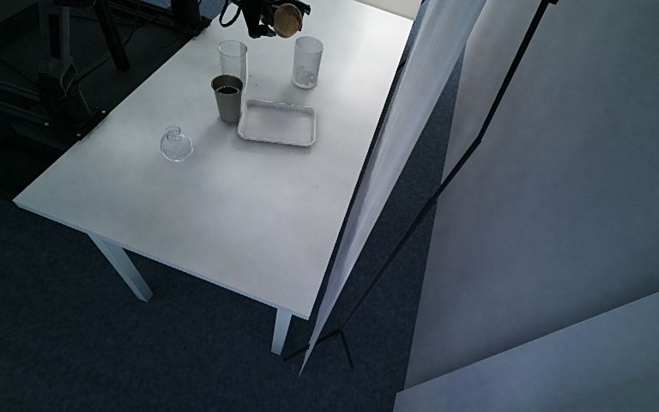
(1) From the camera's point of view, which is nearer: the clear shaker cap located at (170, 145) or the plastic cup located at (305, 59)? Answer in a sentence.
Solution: The nearer to the camera, of the clear shaker cap located at (170, 145) and the plastic cup located at (305, 59), is the clear shaker cap.
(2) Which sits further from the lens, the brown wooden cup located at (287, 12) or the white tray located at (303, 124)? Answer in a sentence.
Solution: Of the two, the white tray located at (303, 124) and the brown wooden cup located at (287, 12), the farther is the white tray.
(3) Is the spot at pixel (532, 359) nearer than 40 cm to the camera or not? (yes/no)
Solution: no
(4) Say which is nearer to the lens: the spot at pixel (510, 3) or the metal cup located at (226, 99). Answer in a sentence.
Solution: Of the spot at pixel (510, 3) and the metal cup located at (226, 99), nearest the camera position is the metal cup located at (226, 99).
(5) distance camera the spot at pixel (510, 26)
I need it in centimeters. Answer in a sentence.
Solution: The depth of the spot at pixel (510, 26) is 188 cm.
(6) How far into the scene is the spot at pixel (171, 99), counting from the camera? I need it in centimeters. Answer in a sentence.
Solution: The spot at pixel (171, 99) sits 110 cm from the camera.
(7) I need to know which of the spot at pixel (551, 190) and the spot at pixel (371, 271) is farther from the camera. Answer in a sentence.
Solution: Of the spot at pixel (551, 190) and the spot at pixel (371, 271), the one with the larger depth is the spot at pixel (371, 271).
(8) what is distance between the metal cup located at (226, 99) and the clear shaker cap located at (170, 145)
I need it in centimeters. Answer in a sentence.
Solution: The segment joining the metal cup located at (226, 99) and the clear shaker cap located at (170, 145) has a length of 20 cm.
